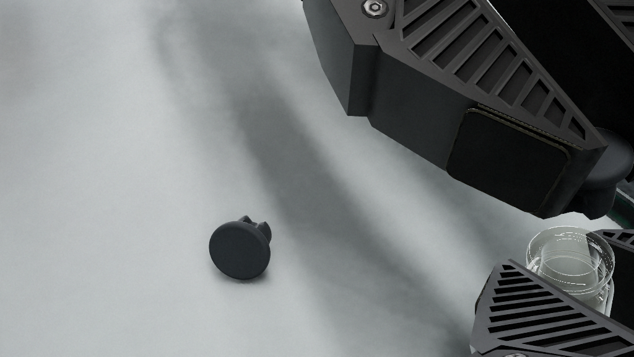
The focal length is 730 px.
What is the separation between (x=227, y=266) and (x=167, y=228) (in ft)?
0.120

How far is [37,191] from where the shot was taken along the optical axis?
0.272m

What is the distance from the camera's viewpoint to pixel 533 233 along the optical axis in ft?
0.719

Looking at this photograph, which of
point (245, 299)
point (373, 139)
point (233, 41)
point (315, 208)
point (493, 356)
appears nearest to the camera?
point (493, 356)

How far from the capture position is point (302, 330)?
204 mm

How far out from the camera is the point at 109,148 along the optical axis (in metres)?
0.287

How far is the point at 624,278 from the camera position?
6.78 inches

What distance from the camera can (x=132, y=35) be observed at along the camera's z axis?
36.1 centimetres

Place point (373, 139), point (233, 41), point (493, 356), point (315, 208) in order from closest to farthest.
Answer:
point (493, 356)
point (315, 208)
point (373, 139)
point (233, 41)

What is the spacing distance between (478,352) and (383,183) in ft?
0.369

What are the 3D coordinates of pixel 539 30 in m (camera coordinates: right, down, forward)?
(0.051, -0.034, 0.167)

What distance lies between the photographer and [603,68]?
15.1 cm

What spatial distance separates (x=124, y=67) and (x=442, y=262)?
19.0 cm

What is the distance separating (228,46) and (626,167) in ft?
0.736

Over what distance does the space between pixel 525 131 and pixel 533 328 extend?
39 mm

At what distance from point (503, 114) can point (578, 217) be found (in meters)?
0.102

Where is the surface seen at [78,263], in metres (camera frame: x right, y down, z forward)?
(-0.078, 0.028, 0.239)

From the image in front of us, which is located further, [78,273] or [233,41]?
[233,41]

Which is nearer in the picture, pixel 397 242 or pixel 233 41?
pixel 397 242

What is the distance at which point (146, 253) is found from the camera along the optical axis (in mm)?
237

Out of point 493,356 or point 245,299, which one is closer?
point 493,356

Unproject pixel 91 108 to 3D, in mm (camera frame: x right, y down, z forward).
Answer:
(-96, -30, 312)

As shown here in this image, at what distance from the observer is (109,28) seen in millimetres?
370
